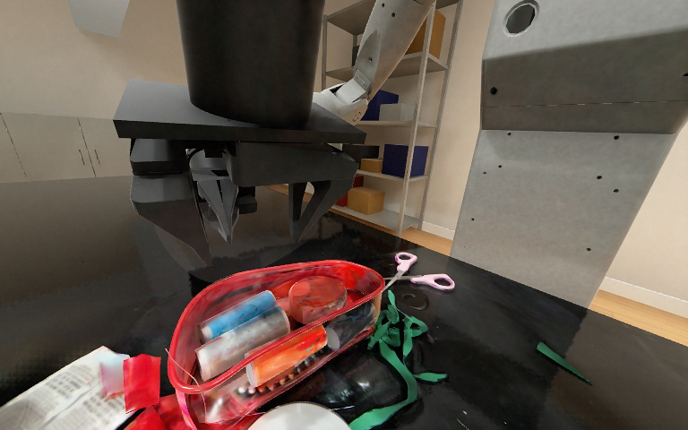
[INFO] the tangled green fabric strip located at (x=384, y=335) camera depth: 19cm
[INFO] the orange thread spool located at (x=286, y=357) distance from the dark grey thread spool located at (x=340, y=331): 4cm
[INFO] the surface at (x=245, y=279) camera depth: 20cm
[INFO] foreground pick, the green triangular fabric scrap located at (x=559, y=360) vs the pink handled scissors located at (x=402, y=265): The green triangular fabric scrap
[INFO] real distance the tangled green fabric strip located at (x=384, y=335) to the green triangular fabric scrap located at (x=559, y=360): 14cm
[INFO] sensor-to-orange thread spool located at (x=286, y=357) distance: 14cm
[INFO] nearer item, the surface at (x=269, y=122) vs the dark grey thread spool located at (x=340, y=331): The surface at (x=269, y=122)
